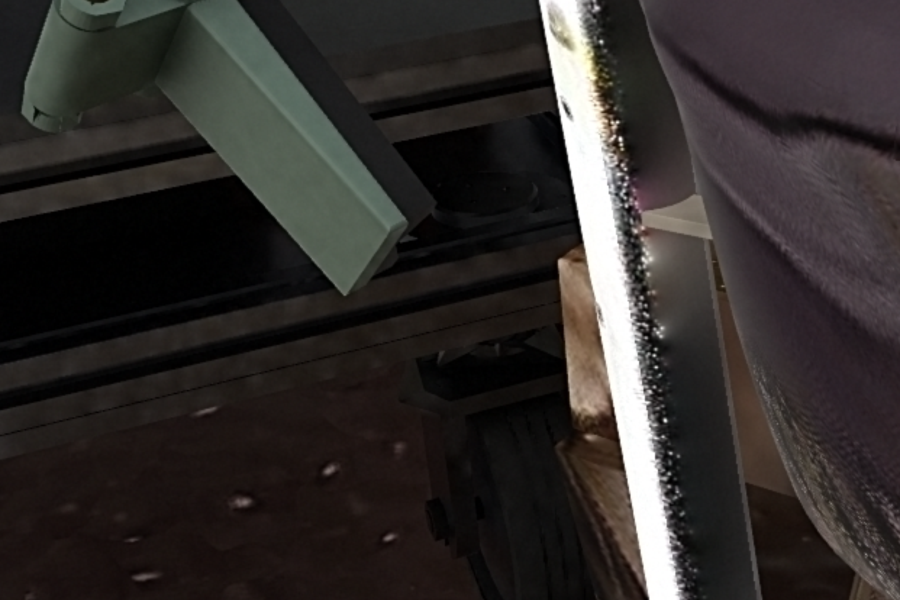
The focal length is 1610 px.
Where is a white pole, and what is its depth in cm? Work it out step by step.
Pixel: (700, 521)
Opposite edges: (588, 267), (710, 246)
Span in pixels = √((710 − 588)² + (267 − 246)²) = 124 px
Physical span ≈ 2.2 cm
Depth = focal length × physical span / span in pixels = 1610 × 2.2 / 124 = 28.6 cm
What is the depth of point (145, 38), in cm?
27.3
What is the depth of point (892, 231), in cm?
17.4
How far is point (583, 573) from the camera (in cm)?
78.2
